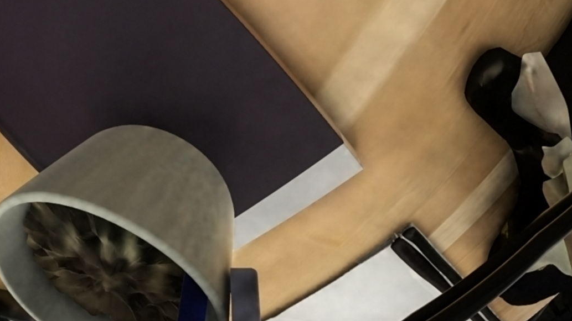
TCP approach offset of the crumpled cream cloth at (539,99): 4.9 cm
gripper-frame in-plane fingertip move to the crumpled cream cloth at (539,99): right: 15.8 cm, then up: 5.0 cm
